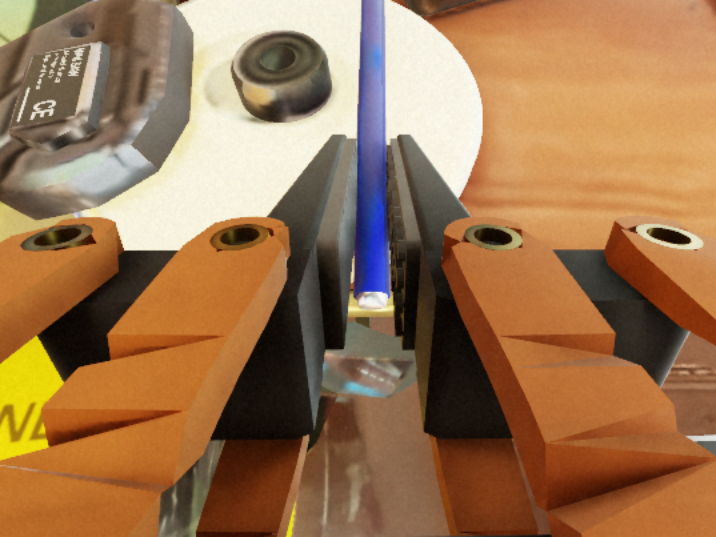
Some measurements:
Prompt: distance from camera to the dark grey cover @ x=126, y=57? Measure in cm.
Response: Around 11.6 centimeters.

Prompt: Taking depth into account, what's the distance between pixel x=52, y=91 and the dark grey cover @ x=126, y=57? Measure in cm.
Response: Around 2.3 centimeters.

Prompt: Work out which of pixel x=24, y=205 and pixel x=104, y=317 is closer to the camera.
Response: Pixel x=104, y=317.

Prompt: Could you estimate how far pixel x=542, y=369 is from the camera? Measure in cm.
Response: Around 2.3 centimeters.

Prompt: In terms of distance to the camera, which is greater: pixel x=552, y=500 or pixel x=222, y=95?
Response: Pixel x=222, y=95.

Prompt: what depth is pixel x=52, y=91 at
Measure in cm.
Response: Around 10.8 centimeters.

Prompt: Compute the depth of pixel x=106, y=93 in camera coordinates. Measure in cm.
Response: Around 11.1 centimeters.

